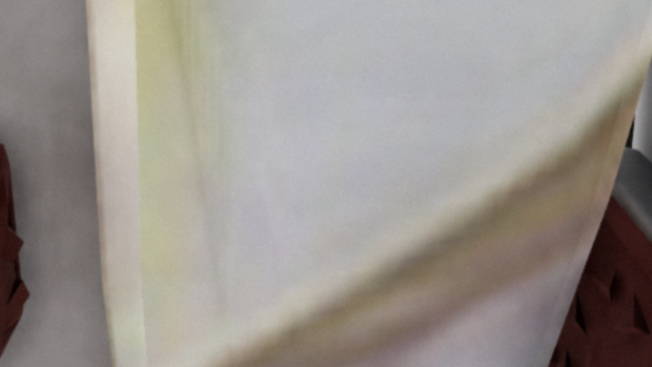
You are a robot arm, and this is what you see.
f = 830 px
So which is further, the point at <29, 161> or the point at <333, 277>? point at <29, 161>
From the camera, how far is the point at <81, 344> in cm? 8.9
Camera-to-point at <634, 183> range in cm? 6.5
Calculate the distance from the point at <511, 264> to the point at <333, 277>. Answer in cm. 1.3
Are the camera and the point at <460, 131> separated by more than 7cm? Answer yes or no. no
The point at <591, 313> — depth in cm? 6.2
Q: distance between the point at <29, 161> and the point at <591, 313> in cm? 5.4
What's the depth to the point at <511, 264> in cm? 5.2
